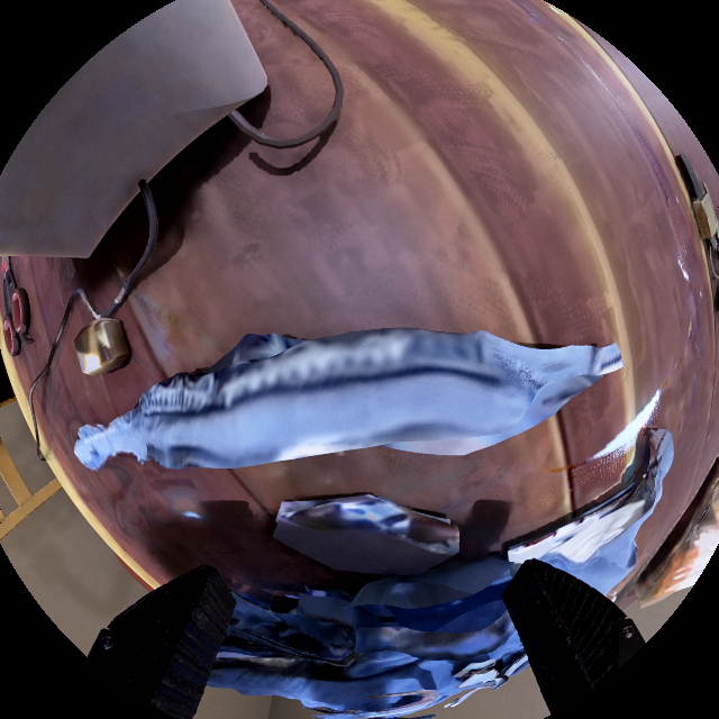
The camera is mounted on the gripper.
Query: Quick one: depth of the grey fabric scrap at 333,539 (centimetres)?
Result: That's 11 cm.
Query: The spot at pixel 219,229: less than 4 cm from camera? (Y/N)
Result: N
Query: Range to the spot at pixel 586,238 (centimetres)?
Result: It's roughly 9 cm from the lens.
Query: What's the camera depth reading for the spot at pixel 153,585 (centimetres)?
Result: I'd say 15 cm.
